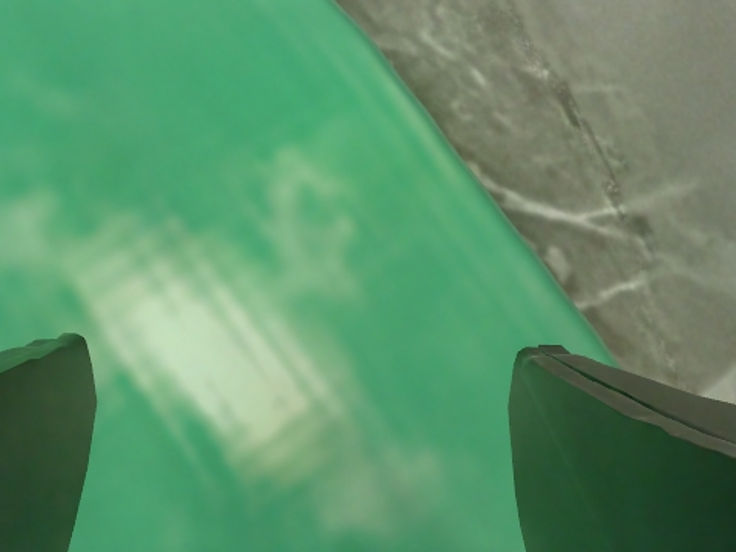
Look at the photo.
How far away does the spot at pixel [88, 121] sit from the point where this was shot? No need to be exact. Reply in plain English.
25 cm, roughly.
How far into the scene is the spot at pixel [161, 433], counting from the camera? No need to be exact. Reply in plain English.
Depth: 24 cm.
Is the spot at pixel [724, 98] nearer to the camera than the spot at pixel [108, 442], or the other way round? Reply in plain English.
The closer one is the spot at pixel [108, 442].
